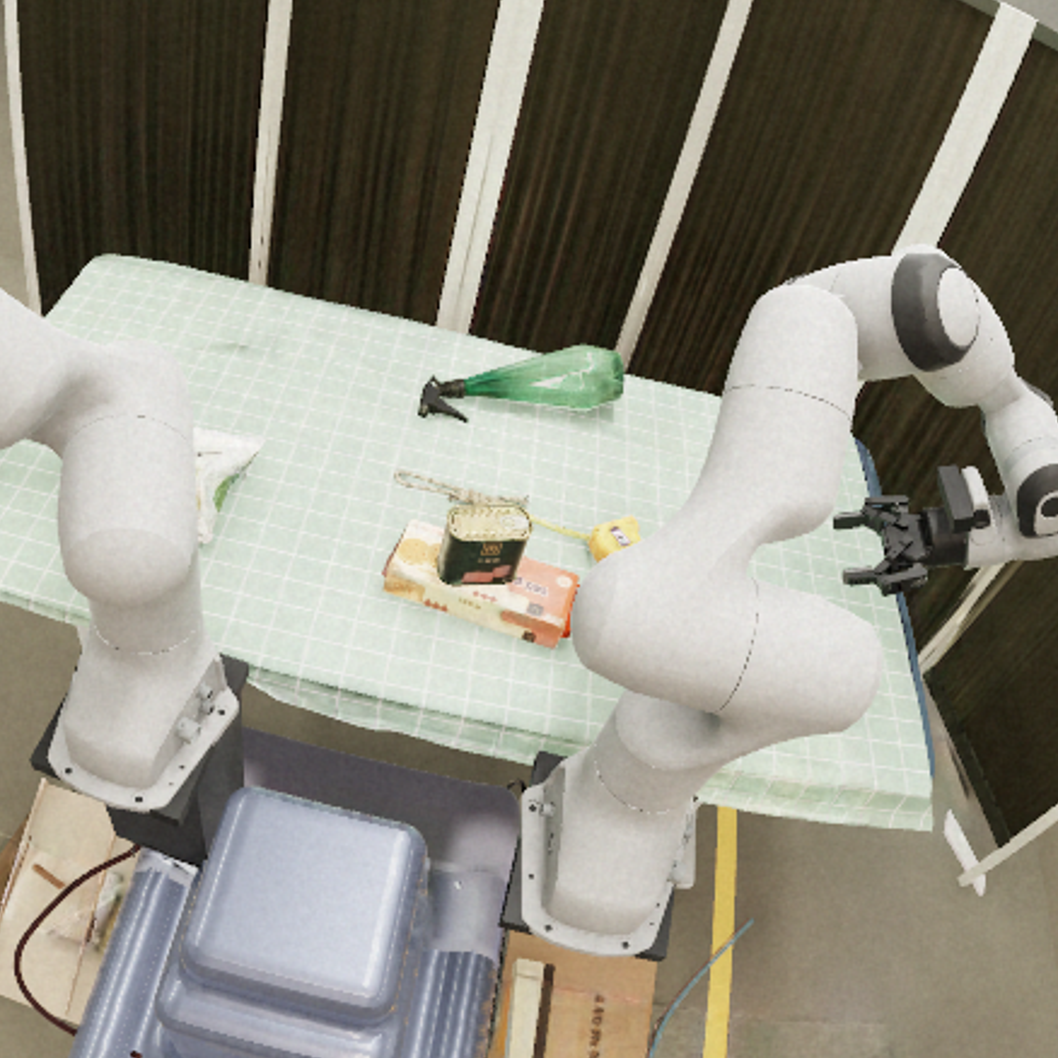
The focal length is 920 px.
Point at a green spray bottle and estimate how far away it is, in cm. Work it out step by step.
Location: (568, 373)
Edge pixels: (466, 378), (625, 378)
Size in the image = 625 - 466 = 159 px
True size ≈ 23.9 cm
Depth = focal length * true size / size in the image = 920 * 23.9 / 159 = 138.3 cm
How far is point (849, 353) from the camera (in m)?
0.679
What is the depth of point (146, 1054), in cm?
93.3
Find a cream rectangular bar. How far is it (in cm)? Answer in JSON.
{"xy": [530, 1035], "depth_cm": 132.5}
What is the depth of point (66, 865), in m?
1.437
